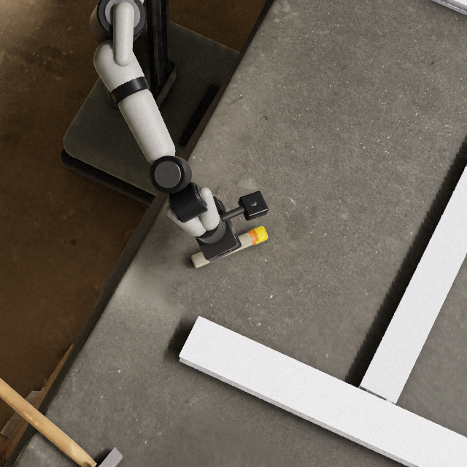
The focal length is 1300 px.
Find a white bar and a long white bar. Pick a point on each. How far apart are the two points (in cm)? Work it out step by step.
White bar: pixel (450, 232), depth ≈ 247.4 cm
Long white bar: pixel (416, 448), depth ≈ 232.5 cm
Gap in the image plane ≈ 39.6 cm
Depth gap = 247.4 − 232.5 = 14.9 cm
Distance = √(gap in the image plane² + depth gap²) = √(39.6² + 14.9²) = 42.3 cm
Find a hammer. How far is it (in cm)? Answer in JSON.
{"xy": [49, 427], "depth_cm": 233.1}
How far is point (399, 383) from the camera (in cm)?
236.8
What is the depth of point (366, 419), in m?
2.34
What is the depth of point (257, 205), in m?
2.31
